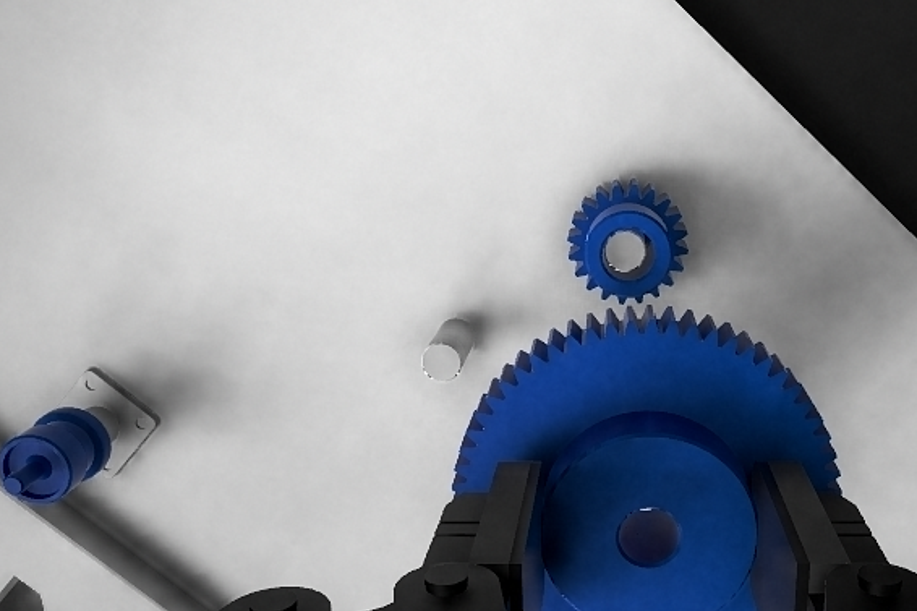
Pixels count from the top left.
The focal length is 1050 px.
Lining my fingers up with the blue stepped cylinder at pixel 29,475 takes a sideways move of 0.110 m left.
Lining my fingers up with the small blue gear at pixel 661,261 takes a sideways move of 0.003 m right.
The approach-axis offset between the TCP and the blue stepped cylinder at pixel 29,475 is 0.028 m.
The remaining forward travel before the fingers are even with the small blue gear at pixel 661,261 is 0.038 m.
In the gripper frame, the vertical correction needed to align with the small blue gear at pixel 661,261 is 0.035 m up.
